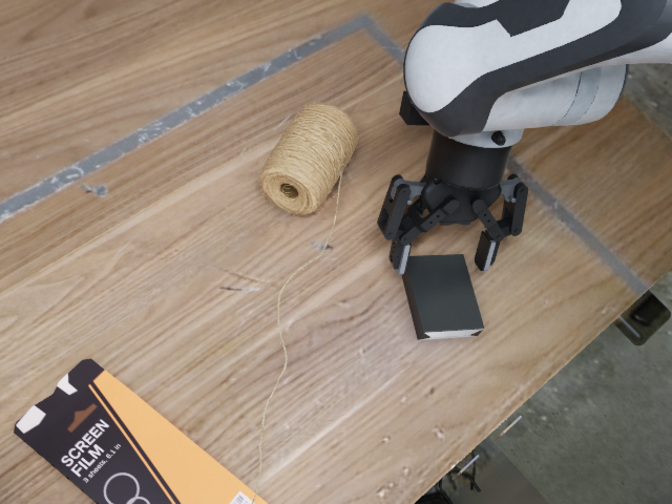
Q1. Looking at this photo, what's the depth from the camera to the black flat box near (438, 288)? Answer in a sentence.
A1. The black flat box near (438, 288) sits 94.1 cm from the camera.

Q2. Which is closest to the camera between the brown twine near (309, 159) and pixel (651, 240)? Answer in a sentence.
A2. Comparing the brown twine near (309, 159) with pixel (651, 240), the nearer to the camera is the brown twine near (309, 159).

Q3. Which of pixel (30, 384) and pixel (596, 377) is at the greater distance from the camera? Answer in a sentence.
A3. Of pixel (30, 384) and pixel (596, 377), the one farther from the camera is pixel (596, 377).

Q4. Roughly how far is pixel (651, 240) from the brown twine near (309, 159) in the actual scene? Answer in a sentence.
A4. The segment joining pixel (651, 240) and the brown twine near (309, 159) has a length of 43.2 cm.

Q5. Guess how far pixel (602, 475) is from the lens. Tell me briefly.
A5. The camera depth at pixel (602, 475) is 164.0 cm.

